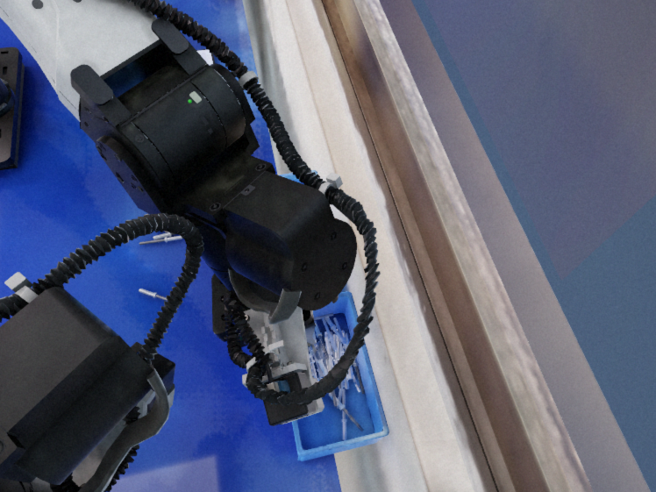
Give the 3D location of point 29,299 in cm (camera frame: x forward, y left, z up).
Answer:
(21.1, 12.6, -2.3)

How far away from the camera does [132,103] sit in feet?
0.867

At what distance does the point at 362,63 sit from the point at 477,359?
11.64 inches

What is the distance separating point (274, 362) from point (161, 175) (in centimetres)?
15.3

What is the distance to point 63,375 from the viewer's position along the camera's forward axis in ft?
0.621

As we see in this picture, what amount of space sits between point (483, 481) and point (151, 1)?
35.2cm

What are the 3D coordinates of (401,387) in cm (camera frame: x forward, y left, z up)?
(37.8, -5.7, -10.9)

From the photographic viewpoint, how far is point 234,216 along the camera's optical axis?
0.909 ft

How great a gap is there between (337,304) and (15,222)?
0.381 m

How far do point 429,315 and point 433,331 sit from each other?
13mm

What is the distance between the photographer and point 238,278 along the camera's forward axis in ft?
1.095

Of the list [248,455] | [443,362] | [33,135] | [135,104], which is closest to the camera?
[135,104]

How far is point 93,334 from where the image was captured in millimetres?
198

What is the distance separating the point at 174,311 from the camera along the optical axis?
291mm

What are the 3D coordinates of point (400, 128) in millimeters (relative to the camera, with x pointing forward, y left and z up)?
(402, -60, 96)

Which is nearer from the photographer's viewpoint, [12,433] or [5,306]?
[12,433]

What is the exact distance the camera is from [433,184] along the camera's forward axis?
1.203 ft

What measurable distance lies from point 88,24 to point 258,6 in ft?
2.449

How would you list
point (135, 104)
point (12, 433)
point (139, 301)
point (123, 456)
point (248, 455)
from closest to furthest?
point (12, 433) → point (123, 456) → point (135, 104) → point (248, 455) → point (139, 301)

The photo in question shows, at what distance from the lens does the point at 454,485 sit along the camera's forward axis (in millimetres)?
347

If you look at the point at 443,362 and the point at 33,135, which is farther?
the point at 33,135

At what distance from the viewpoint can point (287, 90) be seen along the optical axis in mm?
722

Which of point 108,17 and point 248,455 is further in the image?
point 248,455
